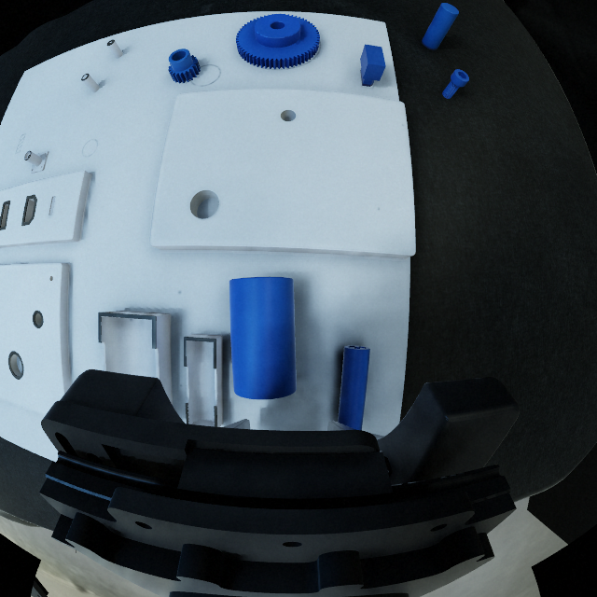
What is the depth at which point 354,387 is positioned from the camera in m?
0.15

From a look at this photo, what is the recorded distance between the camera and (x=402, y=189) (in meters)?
0.16

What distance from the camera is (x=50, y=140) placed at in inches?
6.37

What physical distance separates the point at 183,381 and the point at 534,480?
12.54 inches

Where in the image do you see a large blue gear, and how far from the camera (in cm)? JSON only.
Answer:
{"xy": [277, 45], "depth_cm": 15.7}

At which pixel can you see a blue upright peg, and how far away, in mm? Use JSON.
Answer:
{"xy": [447, 13], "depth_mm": 135}

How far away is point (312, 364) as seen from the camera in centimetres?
16.8

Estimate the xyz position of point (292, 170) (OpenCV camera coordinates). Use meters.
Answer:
(-0.003, -0.071, 0.155)

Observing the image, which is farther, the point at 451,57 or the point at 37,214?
the point at 451,57

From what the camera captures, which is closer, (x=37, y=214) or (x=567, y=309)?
(x=37, y=214)

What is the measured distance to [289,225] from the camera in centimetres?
15.5

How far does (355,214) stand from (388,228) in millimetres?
20

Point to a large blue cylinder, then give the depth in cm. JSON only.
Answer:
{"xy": [264, 374], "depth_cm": 13.4}

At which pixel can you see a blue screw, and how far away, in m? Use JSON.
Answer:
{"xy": [459, 79], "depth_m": 0.154}

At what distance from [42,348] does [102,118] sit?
17.5cm

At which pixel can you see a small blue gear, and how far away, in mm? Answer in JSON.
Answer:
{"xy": [181, 61], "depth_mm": 146}

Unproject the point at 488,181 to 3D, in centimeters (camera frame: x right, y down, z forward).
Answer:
(14.3, -8.8, 18.1)

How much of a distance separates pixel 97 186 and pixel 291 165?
0.444ft

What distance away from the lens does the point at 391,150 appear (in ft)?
0.52

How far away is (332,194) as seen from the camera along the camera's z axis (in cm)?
15.6

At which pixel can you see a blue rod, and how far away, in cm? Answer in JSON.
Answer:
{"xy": [352, 404], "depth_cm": 15.4}

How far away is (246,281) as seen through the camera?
0.443 feet
